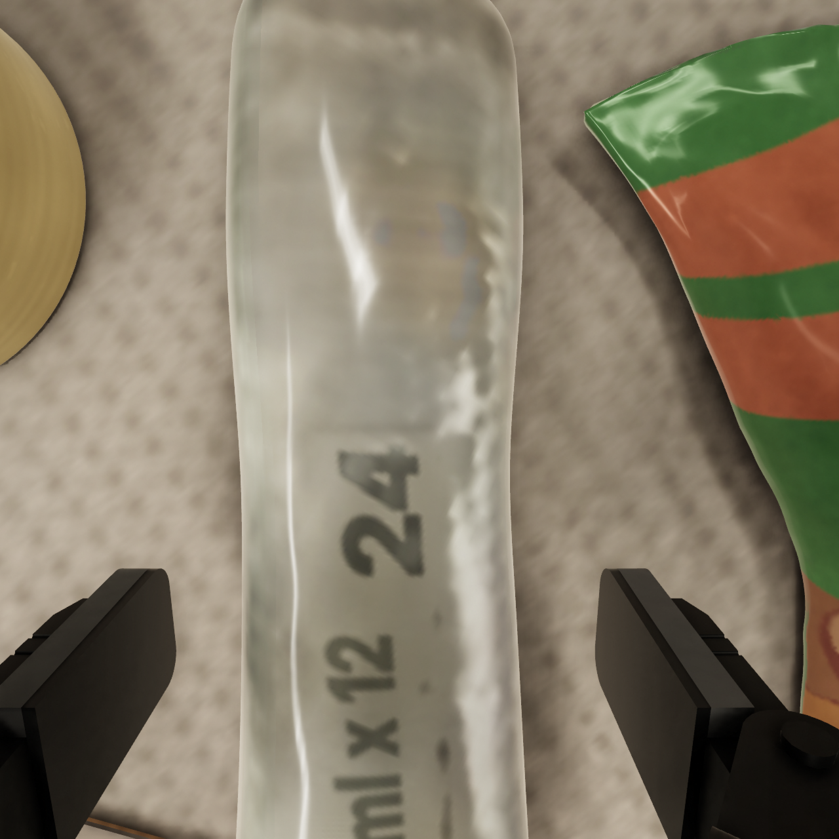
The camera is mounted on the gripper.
How far is the fingertip position from the spot at (803, 558)?
About 8.9 centimetres.
Which way is the spot at (692, 206) from the fingertips, left or right, and how far?
6.0 centimetres right.
Work out how much the end effector should move sideways and vertically to point at the spot at (776, 237).
7.3 centimetres right; 6.5 centimetres up.
